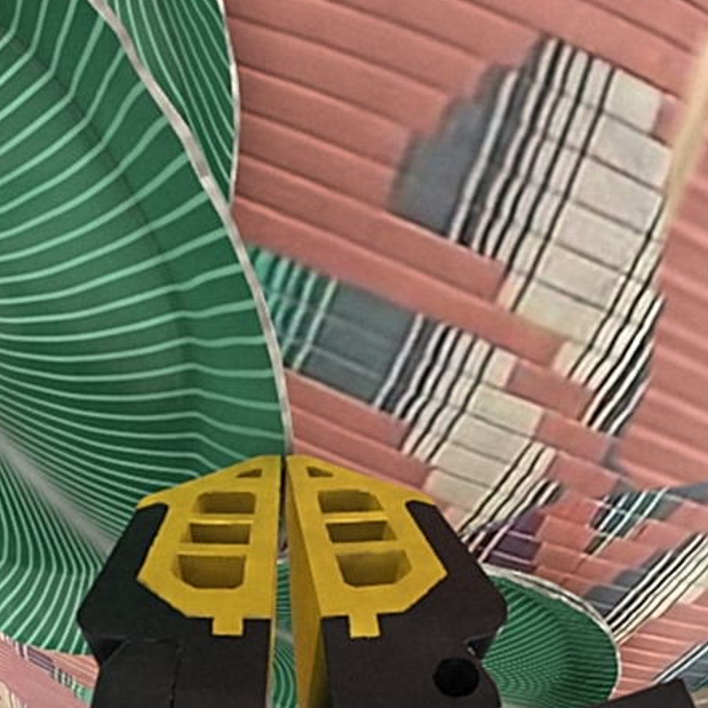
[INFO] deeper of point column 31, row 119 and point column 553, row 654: Point column 553, row 654.
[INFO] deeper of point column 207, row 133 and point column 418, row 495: Point column 207, row 133.
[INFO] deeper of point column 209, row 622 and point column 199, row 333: Point column 199, row 333.
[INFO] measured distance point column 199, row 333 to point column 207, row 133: 10.5 centimeters.
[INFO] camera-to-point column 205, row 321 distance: 12.9 centimeters.
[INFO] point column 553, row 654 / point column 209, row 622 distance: 36.8 centimeters.
